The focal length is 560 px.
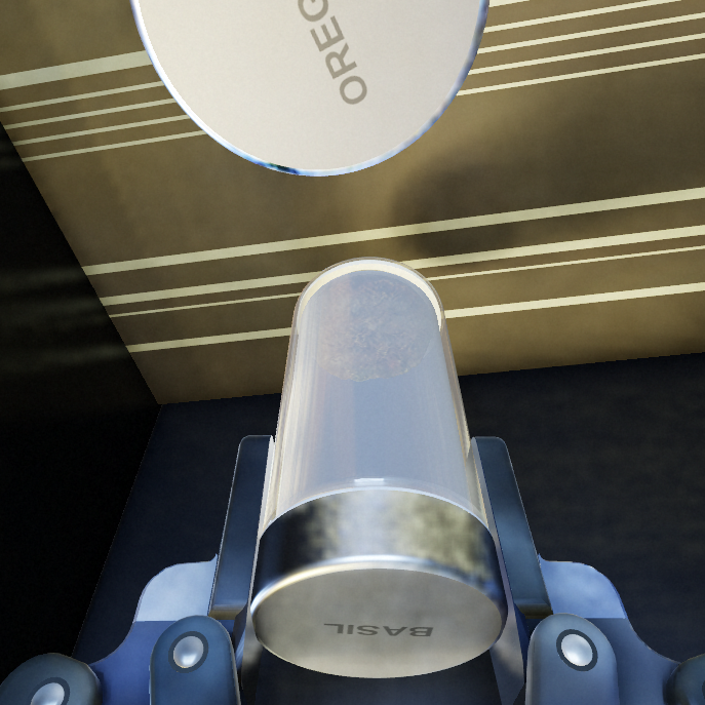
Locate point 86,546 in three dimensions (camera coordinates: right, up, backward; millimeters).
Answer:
(-90, -66, -188)

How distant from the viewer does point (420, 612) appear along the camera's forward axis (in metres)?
0.09

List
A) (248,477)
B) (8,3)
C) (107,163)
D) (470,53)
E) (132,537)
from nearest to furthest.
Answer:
(470,53) → (248,477) → (8,3) → (107,163) → (132,537)

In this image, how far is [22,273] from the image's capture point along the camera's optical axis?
17.1 centimetres

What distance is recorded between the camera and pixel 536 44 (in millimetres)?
153

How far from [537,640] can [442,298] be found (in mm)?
143

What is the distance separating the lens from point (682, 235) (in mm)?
191

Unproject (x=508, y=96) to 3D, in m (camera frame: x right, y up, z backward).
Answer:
(0.045, 0.074, -0.162)

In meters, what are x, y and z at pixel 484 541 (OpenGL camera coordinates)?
(0.022, -0.032, -0.093)

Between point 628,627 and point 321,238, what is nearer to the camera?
point 628,627

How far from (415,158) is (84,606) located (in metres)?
0.18

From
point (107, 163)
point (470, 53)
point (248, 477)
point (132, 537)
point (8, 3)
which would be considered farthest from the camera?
point (132, 537)

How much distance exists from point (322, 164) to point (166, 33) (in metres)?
0.03

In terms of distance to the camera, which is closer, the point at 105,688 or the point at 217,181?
the point at 105,688

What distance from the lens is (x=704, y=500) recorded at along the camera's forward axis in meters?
0.18

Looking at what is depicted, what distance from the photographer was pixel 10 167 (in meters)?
0.17

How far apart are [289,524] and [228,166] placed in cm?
12.6

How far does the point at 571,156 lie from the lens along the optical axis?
0.569 feet

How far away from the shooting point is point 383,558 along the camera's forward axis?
0.08 m

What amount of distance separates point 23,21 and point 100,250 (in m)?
0.07

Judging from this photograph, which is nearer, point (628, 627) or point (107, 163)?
point (628, 627)

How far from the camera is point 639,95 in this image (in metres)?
0.16

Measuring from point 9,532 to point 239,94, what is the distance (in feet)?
0.46
